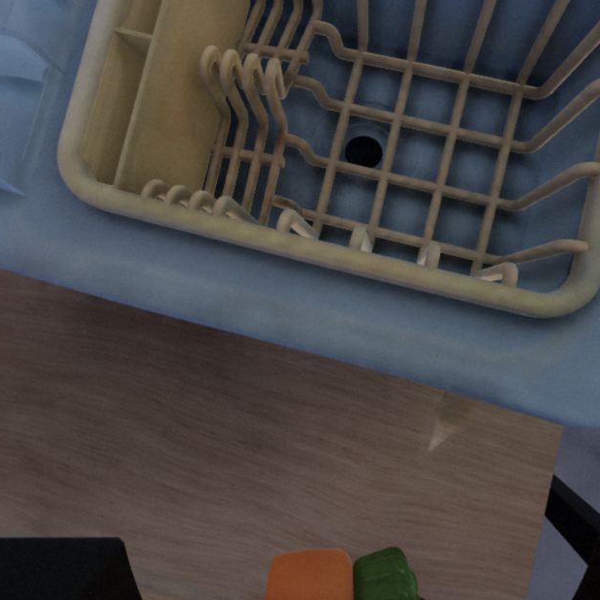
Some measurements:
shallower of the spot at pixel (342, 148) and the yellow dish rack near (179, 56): the yellow dish rack near (179, 56)
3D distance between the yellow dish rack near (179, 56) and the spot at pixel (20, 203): 3.1 inches
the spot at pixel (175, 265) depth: 5.9 inches
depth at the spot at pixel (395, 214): 7.5 inches
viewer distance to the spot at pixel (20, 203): 6.4 inches
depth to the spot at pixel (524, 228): 7.0 inches
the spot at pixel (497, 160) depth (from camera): 7.0 inches
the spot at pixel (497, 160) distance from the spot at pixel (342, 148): 2.8 inches
